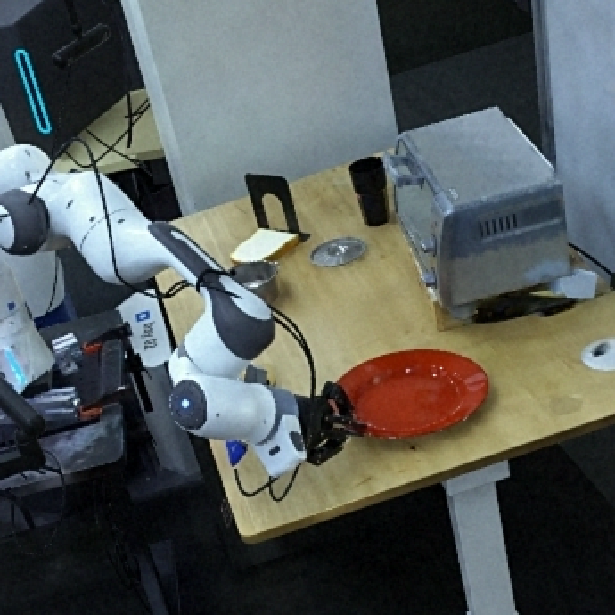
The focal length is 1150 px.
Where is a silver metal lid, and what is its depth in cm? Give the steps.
Pixel: (348, 254)
Edge pixels: (310, 252), (363, 252)
Size in pixels = 363 - 310 = 53 px
True size ≈ 11.5 cm
Distance = focal length · true size / size in pixels = 1150 · 11.5 / 53 = 249.5 cm
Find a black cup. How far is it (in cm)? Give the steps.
Pixel: (378, 209)
Edge pixels: (364, 158), (380, 226)
Size in pixels = √((380 - 364)² + (226 - 158)²) = 70 px
True size ≈ 14.4 cm
Distance = focal length · true size / size in pixels = 1150 · 14.4 / 70 = 236.6 cm
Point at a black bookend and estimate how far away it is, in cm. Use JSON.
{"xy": [252, 180], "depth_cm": 242.8}
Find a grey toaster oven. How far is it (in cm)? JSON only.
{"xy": [514, 223], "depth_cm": 186.6}
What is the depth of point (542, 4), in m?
2.414
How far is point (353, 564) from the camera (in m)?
2.806
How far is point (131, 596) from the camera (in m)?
2.921
